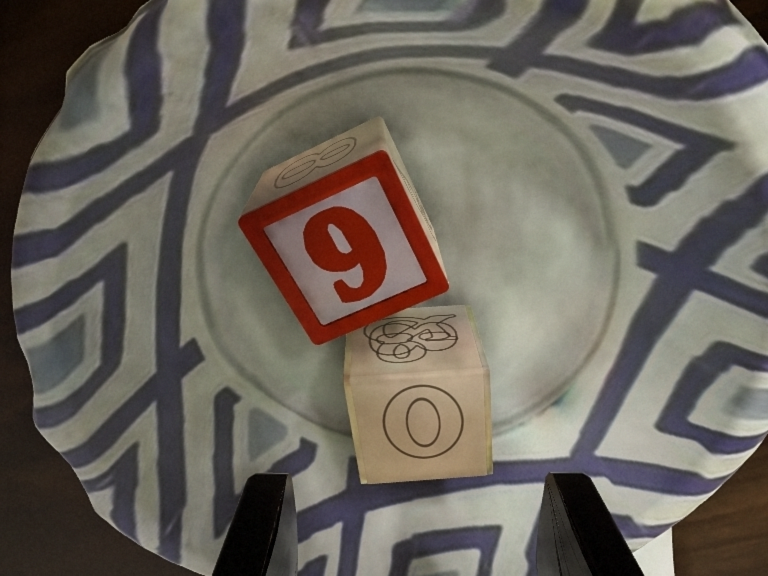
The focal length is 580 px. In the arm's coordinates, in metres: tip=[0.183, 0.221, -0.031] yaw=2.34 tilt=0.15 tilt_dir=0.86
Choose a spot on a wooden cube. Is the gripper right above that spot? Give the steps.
Wooden cube: pixel (416, 365)
Where the gripper would land: (407, 417)
Offset right in the image ≈ 0.002 m
Offset up in the image ≈ 0.012 m
Image right, in the arm's axes = (cos(yaw), sin(yaw)) = (cos(2.34), sin(2.34)) = (-0.696, 0.718)
Image up, in the arm's axes = (-sin(yaw), cos(yaw)) = (-0.718, -0.696)
Move = offset right × image right + offset up × image up = 0.002 × (-0.696, 0.718) + 0.012 × (-0.718, -0.696) = (-0.010, -0.007) m
Goal = tip + move = (0.183, 0.221) + (-0.010, -0.007) = (0.173, 0.214) m
Distance to move = √((-0.010)² + (-0.007)²) = 0.012 m
Lined up (within 0.02 m)? 0.012 < 0.02, so yes
